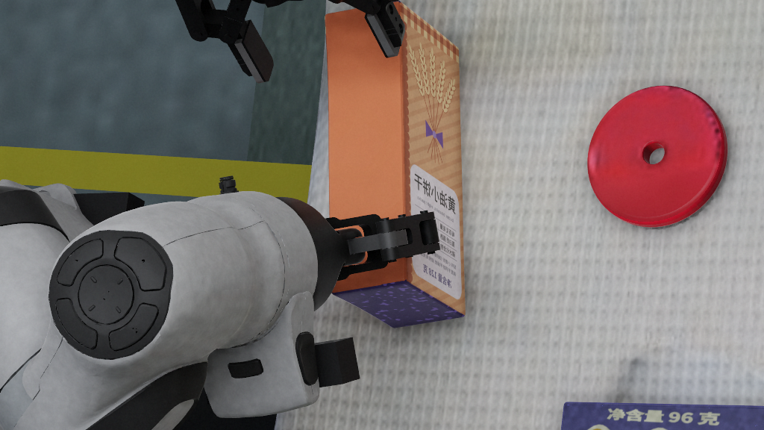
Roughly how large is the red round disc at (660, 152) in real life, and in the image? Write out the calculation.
Physical span ≈ 9.5 cm
Edges: (605, 208), (709, 104)
Span in the image = √((709 - 605)² + (208 - 104)²) = 147 px
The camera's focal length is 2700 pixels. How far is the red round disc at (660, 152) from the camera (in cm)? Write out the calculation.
Depth = focal length × physical span / span in the image = 2700 × 9.5 / 147 = 174.5 cm
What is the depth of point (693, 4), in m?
1.788
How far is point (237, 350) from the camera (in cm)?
156.6
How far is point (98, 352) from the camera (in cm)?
143.8
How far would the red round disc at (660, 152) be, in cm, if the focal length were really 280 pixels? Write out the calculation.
Depth = focal length × physical span / span in the image = 280 × 9.5 / 147 = 18.1 cm
